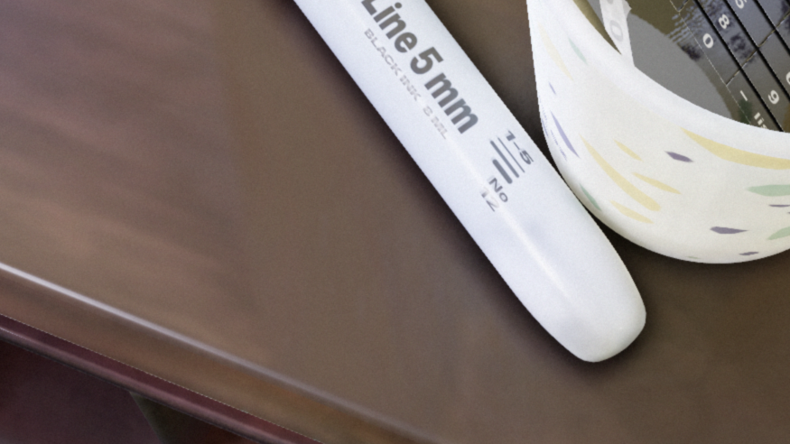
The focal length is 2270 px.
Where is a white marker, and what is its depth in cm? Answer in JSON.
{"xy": [476, 156], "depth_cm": 37.2}
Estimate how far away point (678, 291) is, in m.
0.385
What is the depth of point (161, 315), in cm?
38.2
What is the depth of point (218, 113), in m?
0.392
